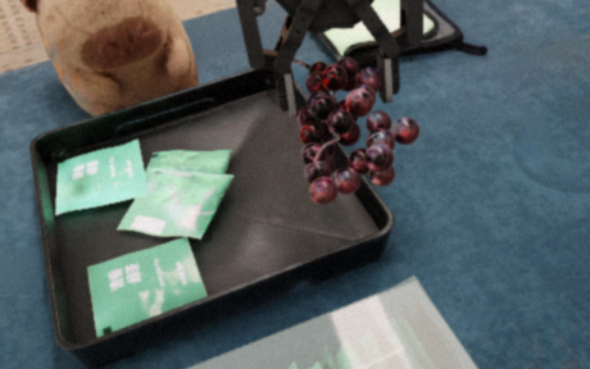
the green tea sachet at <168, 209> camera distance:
57.9 centimeters
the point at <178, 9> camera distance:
127.2 centimeters
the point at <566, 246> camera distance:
52.6 centimeters
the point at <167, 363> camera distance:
48.2 centimeters
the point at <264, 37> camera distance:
80.4 centimeters
